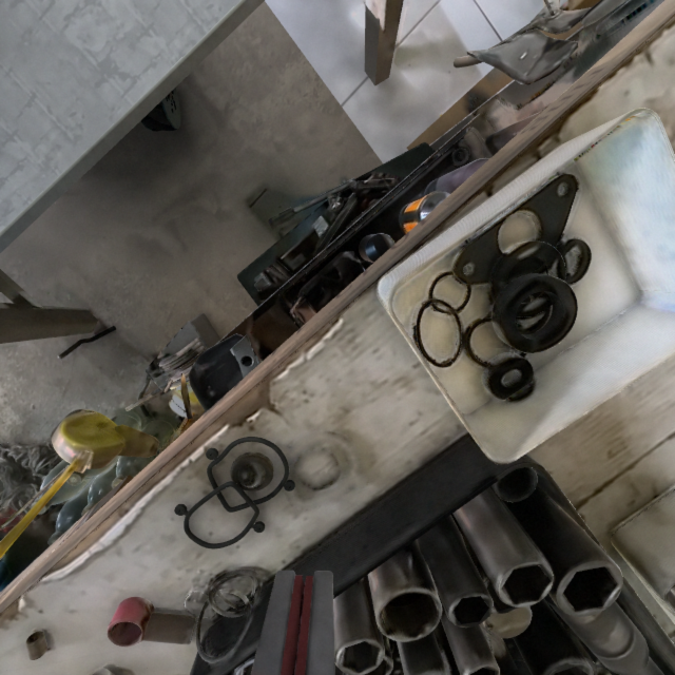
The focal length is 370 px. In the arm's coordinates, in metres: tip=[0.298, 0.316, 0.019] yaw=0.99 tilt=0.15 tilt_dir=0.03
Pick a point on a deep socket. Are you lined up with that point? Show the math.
Deep socket: pixel (504, 567)
Going straight down, the gripper lands at: (304, 443)
Offset right in the picture ≈ 0.081 m
Offset up in the picture ≈ -0.028 m
Picture right, in the arm's axes = (cos(yaw), sin(yaw)) = (cos(0.99), sin(0.99)) = (0.549, 0.836)
Picture up, in the arm's axes = (-sin(yaw), cos(yaw)) = (-0.836, 0.549)
Move = offset right * picture right + offset up * picture up = 0.081 * (0.549, 0.836) + (-0.028) * (-0.836, 0.549) = (0.068, 0.052) m
Goal = tip + move = (0.298, 0.316) + (0.068, 0.052) = (0.366, 0.368) m
Distance to move = sqrt(0.068^2 + 0.052^2) = 0.086 m
Lined up (within 0.02 m)? 0.086 >= 0.02, so no
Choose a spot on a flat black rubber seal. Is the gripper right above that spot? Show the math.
Flat black rubber seal: pixel (517, 252)
Going straight down, the gripper lands at: (304, 443)
Offset right in the picture ≈ 0.096 m
Offset up in the picture ≈ 0.095 m
Picture right, in the arm's axes = (cos(yaw), sin(yaw)) = (cos(0.99), sin(0.99)) = (0.549, 0.836)
Picture up, in the arm's axes = (-sin(yaw), cos(yaw)) = (-0.836, 0.549)
Move = offset right * picture right + offset up * picture up = 0.096 * (0.549, 0.836) + 0.095 * (-0.836, 0.549) = (-0.027, 0.132) m
Goal = tip + move = (0.298, 0.316) + (-0.027, 0.132) = (0.271, 0.448) m
Distance to move = sqrt((-0.027)^2 + 0.132^2) = 0.135 m
Lined up (within 0.02 m)? 0.135 >= 0.02, so no
